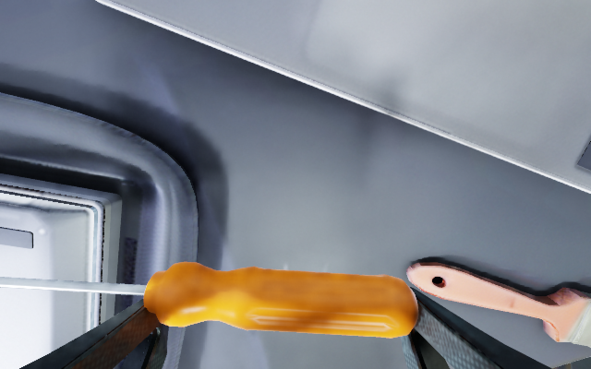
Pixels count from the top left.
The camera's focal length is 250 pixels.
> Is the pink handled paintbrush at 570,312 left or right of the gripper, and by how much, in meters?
0.193 meters right to line up with the pink handled paintbrush at 570,312.
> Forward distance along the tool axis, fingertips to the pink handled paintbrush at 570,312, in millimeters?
52 millimeters in the pointing direction.
